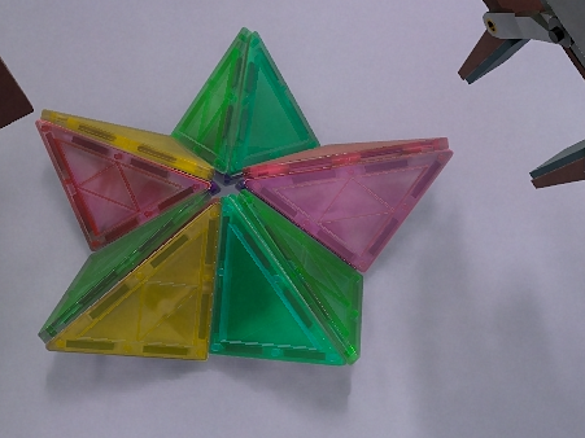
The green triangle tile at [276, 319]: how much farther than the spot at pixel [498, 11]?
Something like 93 mm.
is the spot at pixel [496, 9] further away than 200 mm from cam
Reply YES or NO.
YES.
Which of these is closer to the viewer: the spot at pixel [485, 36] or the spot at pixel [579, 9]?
It looks like the spot at pixel [579, 9] is nearer.
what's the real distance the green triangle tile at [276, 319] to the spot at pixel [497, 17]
Roughly 164 mm in a straight line.
